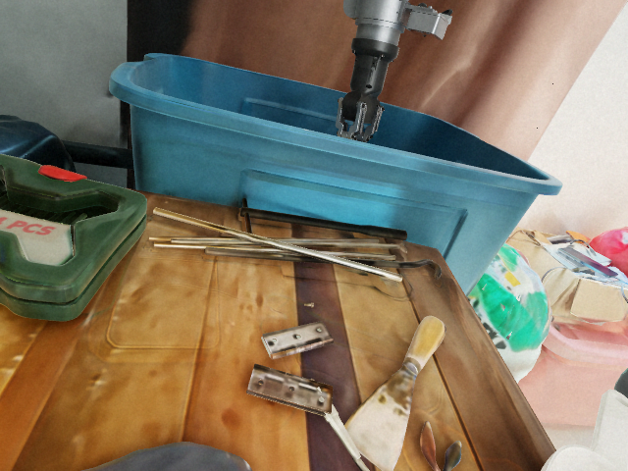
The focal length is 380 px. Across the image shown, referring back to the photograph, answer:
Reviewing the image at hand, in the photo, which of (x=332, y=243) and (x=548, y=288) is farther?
(x=548, y=288)

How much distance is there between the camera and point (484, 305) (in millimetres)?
873

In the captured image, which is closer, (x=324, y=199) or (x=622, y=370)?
(x=324, y=199)

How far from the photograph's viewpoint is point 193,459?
0.22 m

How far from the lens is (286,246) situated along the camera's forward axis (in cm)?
43.0

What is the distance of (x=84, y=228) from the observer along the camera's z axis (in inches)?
12.70

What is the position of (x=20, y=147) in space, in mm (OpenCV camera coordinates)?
(-573, -171, 743)

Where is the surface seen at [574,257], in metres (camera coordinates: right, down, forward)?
(0.792, 0.067, 1.158)

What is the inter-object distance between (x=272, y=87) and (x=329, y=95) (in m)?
0.14

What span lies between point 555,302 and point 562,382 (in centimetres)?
26.0

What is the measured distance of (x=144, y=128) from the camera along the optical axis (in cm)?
44.4

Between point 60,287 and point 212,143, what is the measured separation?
241 mm

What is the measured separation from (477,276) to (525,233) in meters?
0.80

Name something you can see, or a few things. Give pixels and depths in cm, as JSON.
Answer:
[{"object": "steel rod", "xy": [329, 257], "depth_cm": 43.5}, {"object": "putty knife", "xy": [378, 414], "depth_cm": 30.5}, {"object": "metal hinge", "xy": [309, 397], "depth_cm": 28.9}, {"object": "steel hinge", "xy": [305, 338], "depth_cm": 34.2}]

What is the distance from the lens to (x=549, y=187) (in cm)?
54.7

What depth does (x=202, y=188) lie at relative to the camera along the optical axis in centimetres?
48.3

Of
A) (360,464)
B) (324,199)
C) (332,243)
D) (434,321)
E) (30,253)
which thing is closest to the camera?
(360,464)

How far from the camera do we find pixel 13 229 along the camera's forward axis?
306 millimetres
